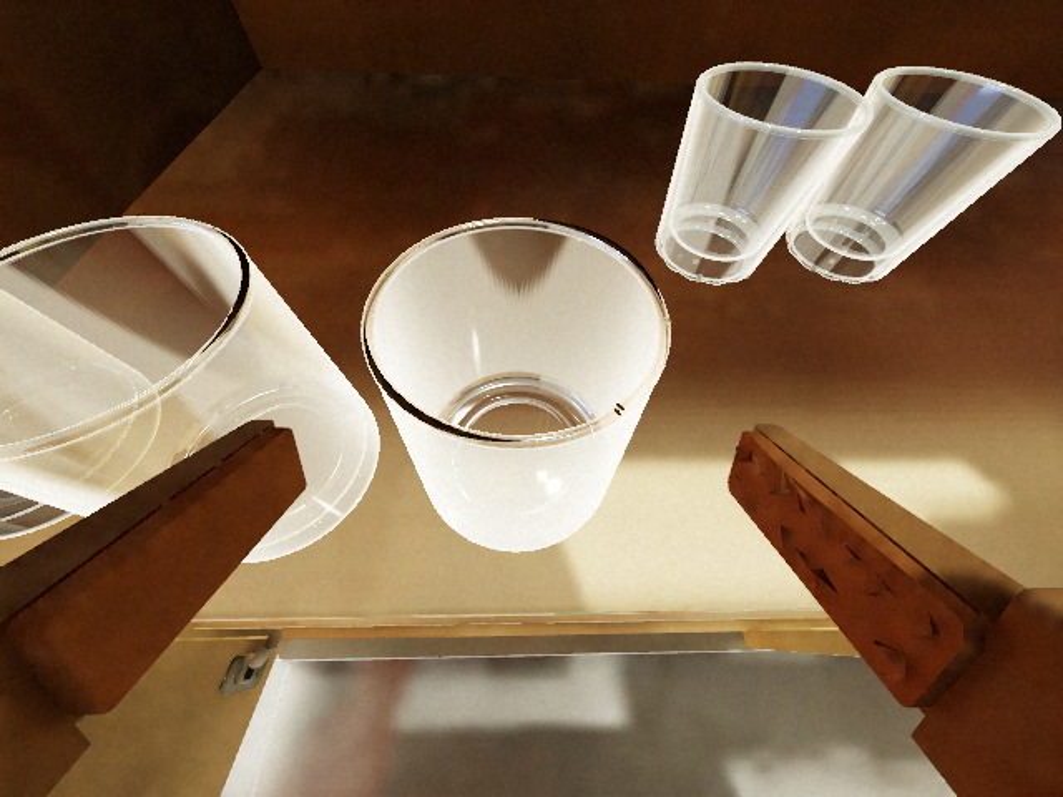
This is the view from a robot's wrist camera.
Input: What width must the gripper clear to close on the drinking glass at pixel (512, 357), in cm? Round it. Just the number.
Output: 7
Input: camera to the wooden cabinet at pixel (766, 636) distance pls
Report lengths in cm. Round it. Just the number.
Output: 39
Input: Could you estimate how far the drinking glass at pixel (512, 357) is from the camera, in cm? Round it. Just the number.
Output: 16
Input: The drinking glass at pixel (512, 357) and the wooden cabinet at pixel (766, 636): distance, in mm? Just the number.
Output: 439
